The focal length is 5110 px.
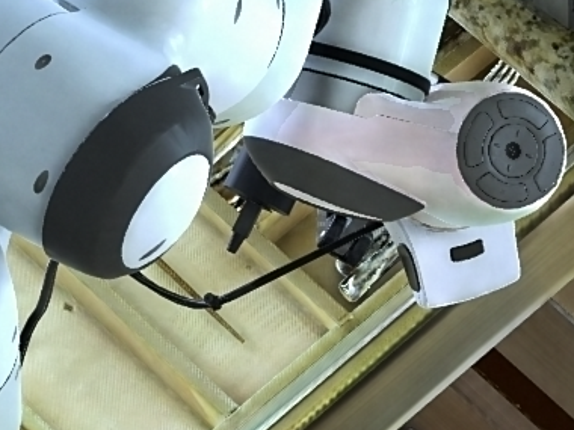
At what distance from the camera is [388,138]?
114.24 inches

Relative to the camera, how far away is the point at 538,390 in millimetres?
4043

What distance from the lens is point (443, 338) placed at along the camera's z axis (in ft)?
10.957

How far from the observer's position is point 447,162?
2.892 meters

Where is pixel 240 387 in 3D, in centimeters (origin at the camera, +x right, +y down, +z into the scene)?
(-3.0, 11.2, 331.7)

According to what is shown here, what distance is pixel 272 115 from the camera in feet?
9.572

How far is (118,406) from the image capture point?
10.874 ft

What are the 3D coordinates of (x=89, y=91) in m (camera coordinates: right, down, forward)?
(-0.098, -0.061, 2.539)

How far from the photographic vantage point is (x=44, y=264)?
3360 millimetres

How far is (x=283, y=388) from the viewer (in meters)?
3.281

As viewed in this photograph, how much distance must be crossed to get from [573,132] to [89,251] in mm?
882

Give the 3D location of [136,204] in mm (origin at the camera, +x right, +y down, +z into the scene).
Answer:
(-74, -5, 2528)

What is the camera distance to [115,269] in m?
2.556
